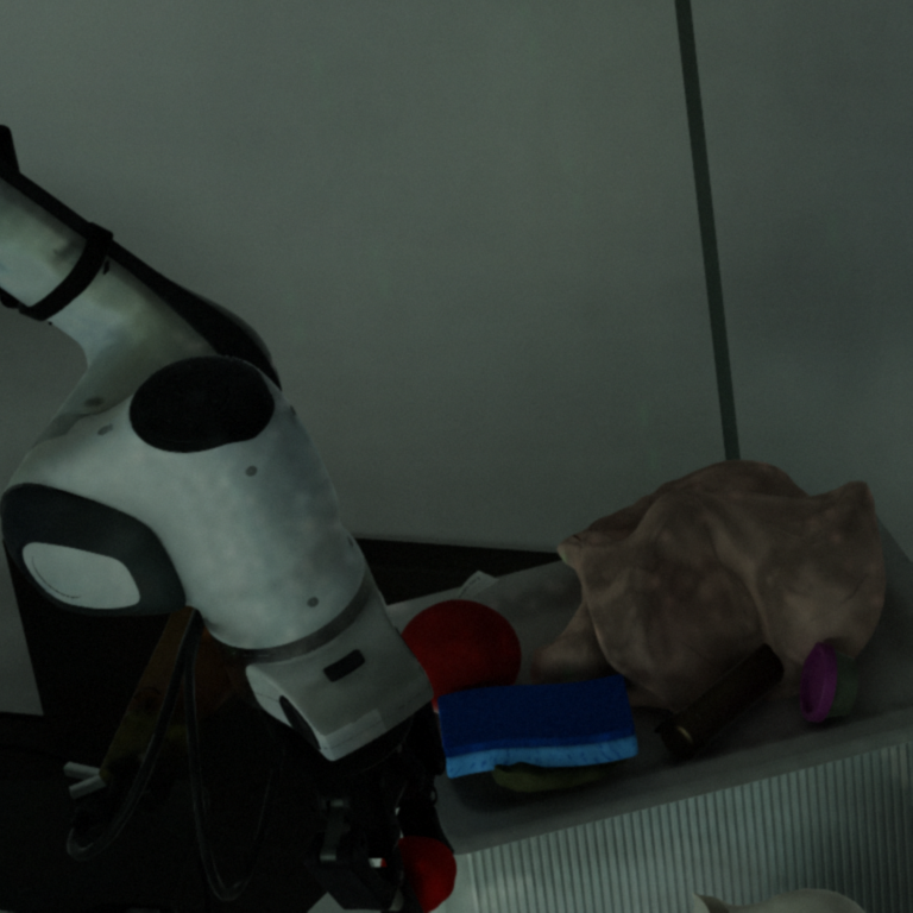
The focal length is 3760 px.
1. How long do you think the blue sponge seen at (586, 730) is? Answer in a sentence.
Along its longest axis, the blue sponge seen at (586, 730) measures 0.4 ft.
2. Compute the depth of the blue sponge seen at (586, 730) in camera coordinates. Answer in a sentence.
The camera sees the blue sponge seen at (586, 730) at a depth of 7.0 ft.
